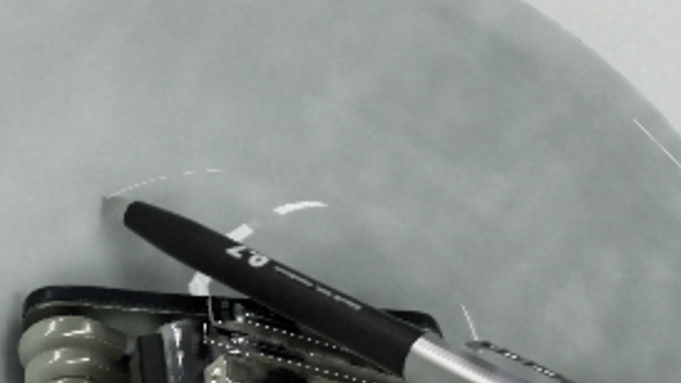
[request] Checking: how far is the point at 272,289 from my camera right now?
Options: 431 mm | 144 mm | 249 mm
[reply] 249 mm
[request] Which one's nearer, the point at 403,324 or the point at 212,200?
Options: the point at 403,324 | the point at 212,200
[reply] the point at 403,324
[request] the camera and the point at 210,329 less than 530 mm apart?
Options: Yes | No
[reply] Yes
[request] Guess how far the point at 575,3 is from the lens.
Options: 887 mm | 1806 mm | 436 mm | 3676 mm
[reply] 436 mm
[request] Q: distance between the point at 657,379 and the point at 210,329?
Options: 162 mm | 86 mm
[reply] 86 mm
